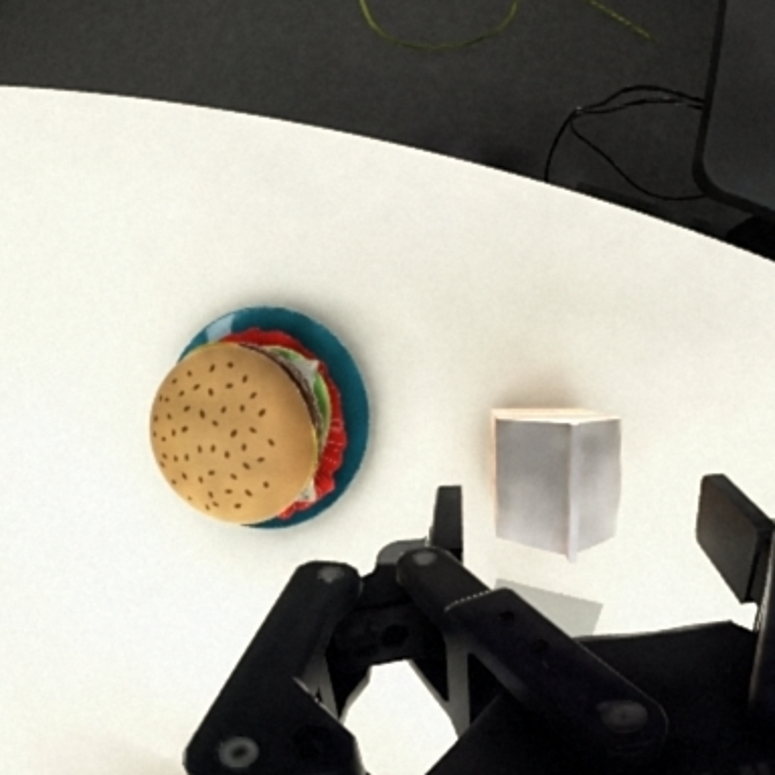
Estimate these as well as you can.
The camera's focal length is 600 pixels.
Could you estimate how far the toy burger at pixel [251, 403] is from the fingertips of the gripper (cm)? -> 11.2 cm
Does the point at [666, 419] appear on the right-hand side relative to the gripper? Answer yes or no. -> yes
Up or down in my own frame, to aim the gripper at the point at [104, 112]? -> up
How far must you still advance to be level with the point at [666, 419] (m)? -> 0.090 m
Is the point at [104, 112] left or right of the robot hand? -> left
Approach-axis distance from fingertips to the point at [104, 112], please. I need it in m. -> 0.137 m
